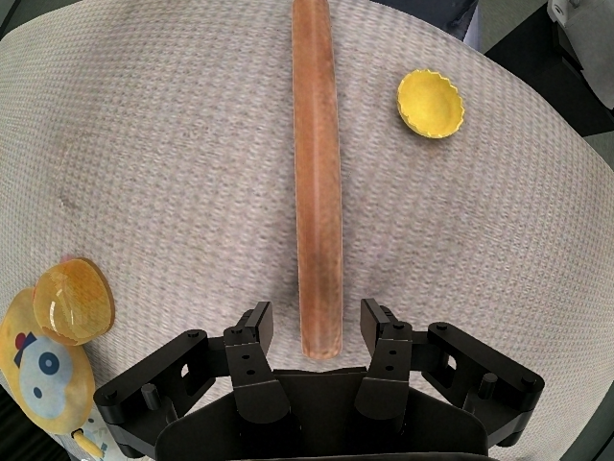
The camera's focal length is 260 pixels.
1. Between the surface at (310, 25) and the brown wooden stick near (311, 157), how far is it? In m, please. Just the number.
0.087
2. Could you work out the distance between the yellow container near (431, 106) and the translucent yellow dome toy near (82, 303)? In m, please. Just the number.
0.288
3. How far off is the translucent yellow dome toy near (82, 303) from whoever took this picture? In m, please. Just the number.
0.140
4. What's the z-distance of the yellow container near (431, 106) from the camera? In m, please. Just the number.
0.154
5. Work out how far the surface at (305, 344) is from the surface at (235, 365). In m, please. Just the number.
0.088
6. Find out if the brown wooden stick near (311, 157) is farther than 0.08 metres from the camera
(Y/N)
Y
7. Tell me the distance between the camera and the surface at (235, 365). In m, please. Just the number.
0.070
